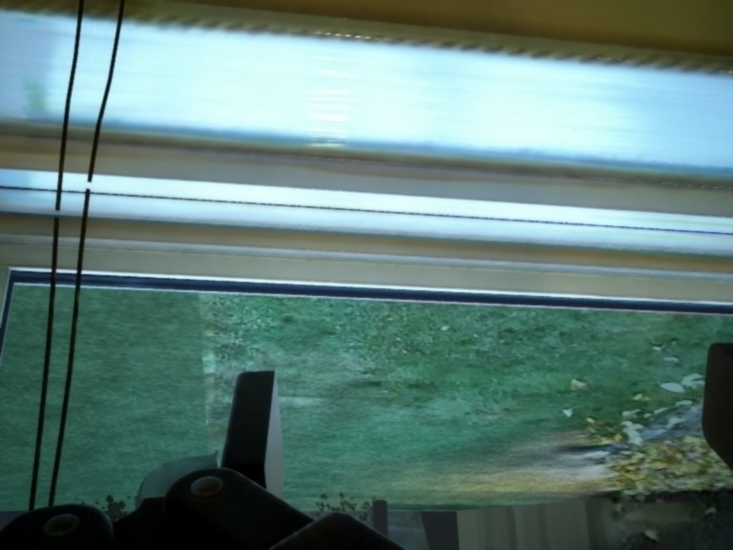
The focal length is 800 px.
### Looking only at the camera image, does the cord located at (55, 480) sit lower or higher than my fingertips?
Lower.

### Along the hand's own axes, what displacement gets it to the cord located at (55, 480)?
11.8 centimetres left / 6.8 centimetres down / 7.4 centimetres forward.

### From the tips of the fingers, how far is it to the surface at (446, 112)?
22.8 centimetres.

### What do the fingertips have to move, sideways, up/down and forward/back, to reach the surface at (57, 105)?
15.0 centimetres left / 3.3 centimetres up / 22.6 centimetres forward.

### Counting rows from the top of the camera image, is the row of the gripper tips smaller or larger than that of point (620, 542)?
Smaller.

